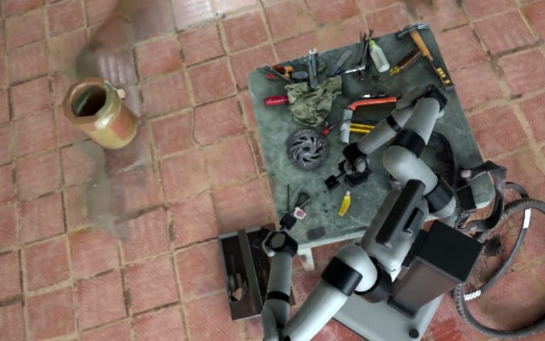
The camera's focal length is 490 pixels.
I want to know how far the white squeeze bottle at (378, 58) is from the camera. In feet, please. -> Approximately 6.3 ft.
Identify the one closer to the camera: the knobby bike tyre at (530, 327) or the black inner tube at (467, 194). -> The black inner tube.
Depth reading at the green rag at (321, 98) (feet)? -> Approximately 6.2 ft.
What depth would a depth sensor at the camera report for the surface at (440, 201) (feet)? -> Approximately 4.2 ft.
What depth would a depth sensor at the camera report for the surface at (145, 188) (feet)? -> Approximately 8.8 ft.
